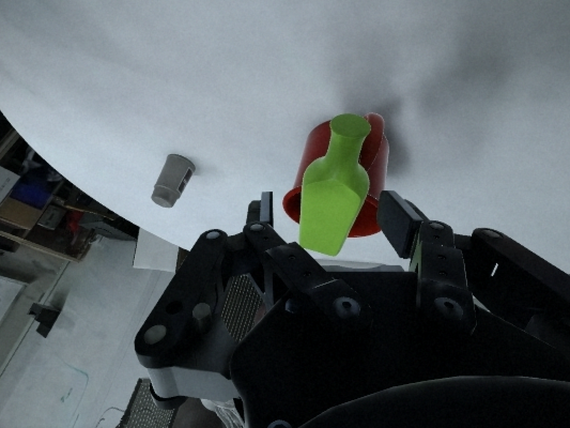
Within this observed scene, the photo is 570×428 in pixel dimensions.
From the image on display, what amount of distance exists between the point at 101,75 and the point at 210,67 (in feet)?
0.442

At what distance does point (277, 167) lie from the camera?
347 millimetres

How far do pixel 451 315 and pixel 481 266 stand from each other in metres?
0.061

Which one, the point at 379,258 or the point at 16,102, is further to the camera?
the point at 379,258

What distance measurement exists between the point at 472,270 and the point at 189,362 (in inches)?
4.51

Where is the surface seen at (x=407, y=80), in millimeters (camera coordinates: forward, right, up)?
(210, 90, 99)

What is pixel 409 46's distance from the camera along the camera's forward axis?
0.188m

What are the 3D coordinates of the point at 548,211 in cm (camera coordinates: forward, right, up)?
(30.5, 26.8, 0.3)

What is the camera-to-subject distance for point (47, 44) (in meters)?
0.251

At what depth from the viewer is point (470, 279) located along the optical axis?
12.3cm

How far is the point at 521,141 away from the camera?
0.236m

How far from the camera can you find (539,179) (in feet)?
0.880

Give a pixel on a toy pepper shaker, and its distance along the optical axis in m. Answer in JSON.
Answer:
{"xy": [166, 196], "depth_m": 0.354}

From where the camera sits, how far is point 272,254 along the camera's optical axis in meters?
0.095

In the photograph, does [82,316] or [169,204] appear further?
[82,316]

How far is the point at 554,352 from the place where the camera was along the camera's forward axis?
7.5 cm

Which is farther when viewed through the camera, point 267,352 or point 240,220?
point 240,220

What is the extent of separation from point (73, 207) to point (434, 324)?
1.602m
